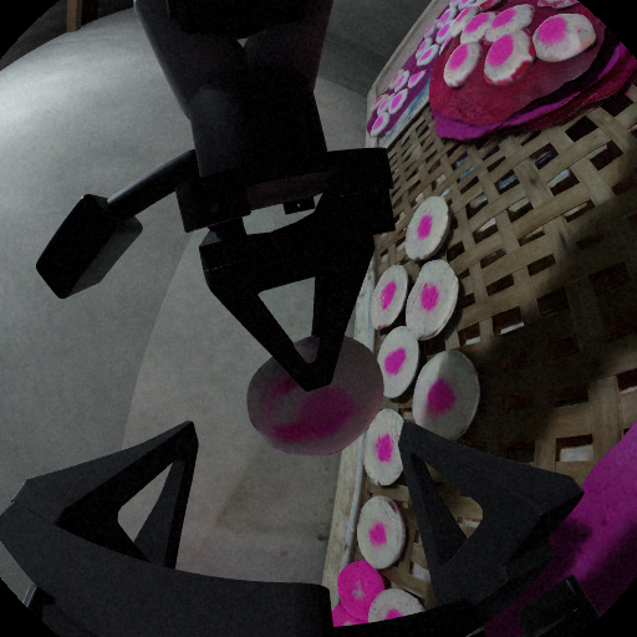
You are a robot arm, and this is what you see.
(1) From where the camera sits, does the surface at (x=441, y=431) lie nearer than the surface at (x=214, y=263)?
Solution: No
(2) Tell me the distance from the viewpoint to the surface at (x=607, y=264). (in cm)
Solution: 10.9 cm
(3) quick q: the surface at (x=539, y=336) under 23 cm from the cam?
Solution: Yes
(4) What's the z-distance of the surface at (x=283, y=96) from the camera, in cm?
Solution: 8.0 cm
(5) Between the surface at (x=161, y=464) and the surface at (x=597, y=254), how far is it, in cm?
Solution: 25.3 cm
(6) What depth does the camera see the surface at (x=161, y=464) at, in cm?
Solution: 7.3 cm
